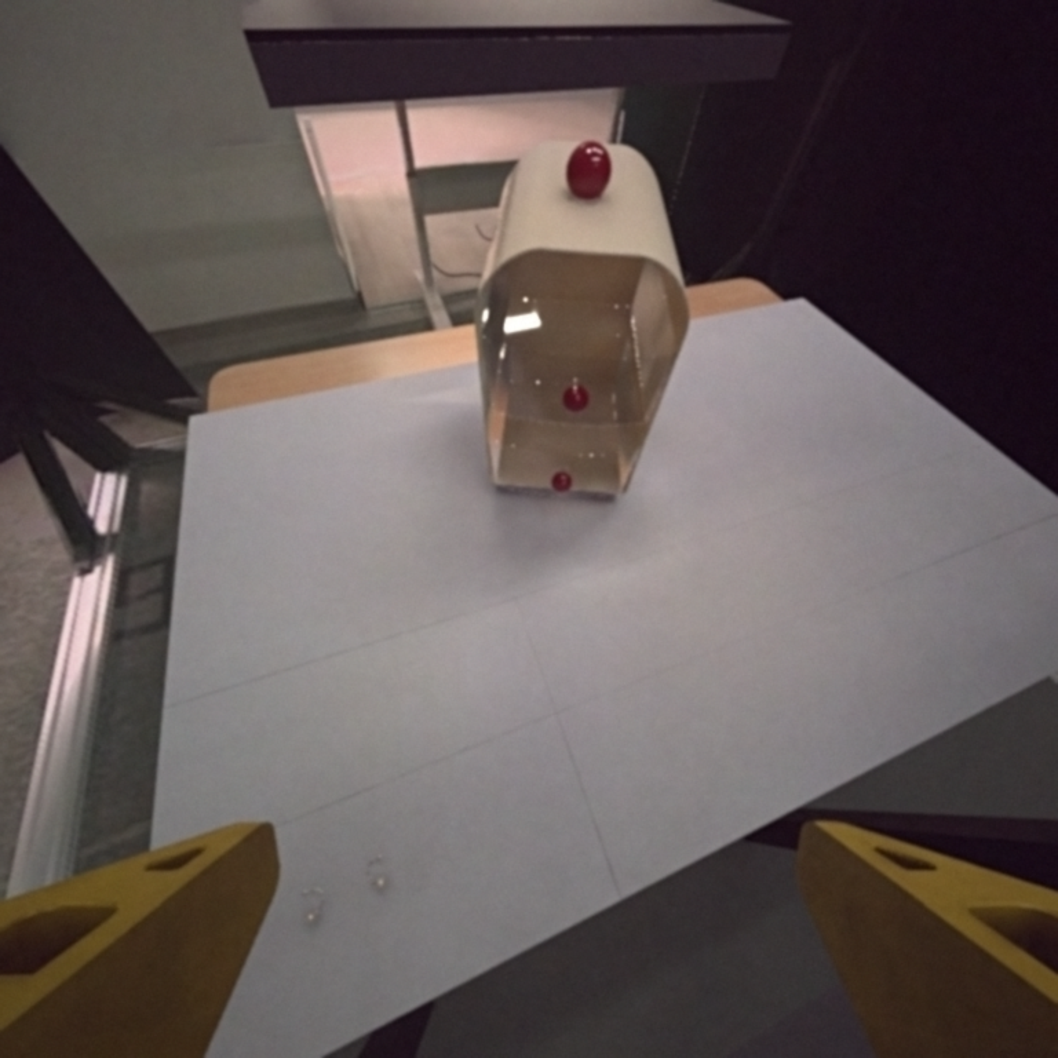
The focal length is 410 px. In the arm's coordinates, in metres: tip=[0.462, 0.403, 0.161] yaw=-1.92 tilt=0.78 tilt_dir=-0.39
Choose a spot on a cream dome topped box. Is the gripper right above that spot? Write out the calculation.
Cream dome topped box: at (562, 254)
Where the gripper would land: (518, 809)
Gap right in the picture ≈ 0.028 m
Gap up in the picture ≈ 0.379 m
Picture right, in the arm's axes = (cos(yaw), sin(yaw)) = (cos(-1.92), sin(-1.92)) = (-0.342, -0.940)
Picture up, in the arm's axes = (-sin(yaw), cos(yaw)) = (0.940, -0.342)
Move = gap right × picture right + gap up × picture up = 0.028 × (-0.342, -0.940) + 0.379 × (0.940, -0.342) = (0.347, -0.156) m
New position = tip + move = (0.462, 0.403) + (0.347, -0.156) = (0.809, 0.247) m
Distance to move = √(0.347² + (-0.156)²) = 0.380 m
Lined up (within 0.02 m)? 0.380 ≥ 0.02, so no
